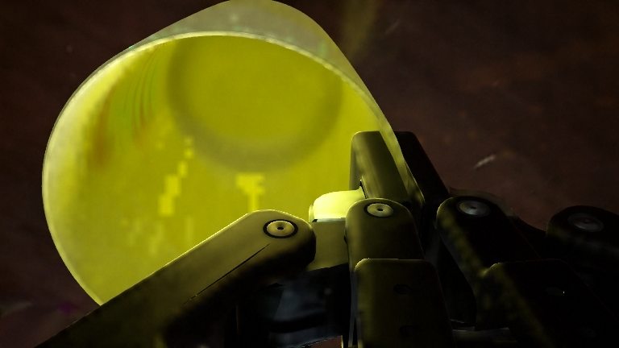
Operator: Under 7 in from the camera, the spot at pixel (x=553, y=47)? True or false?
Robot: false
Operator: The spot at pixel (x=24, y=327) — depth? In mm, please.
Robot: 308
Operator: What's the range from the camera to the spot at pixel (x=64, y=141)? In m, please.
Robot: 0.152
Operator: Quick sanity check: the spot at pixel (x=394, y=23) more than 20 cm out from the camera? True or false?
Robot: true
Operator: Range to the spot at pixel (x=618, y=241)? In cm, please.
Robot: 12.0
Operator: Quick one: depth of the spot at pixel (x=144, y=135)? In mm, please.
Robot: 206
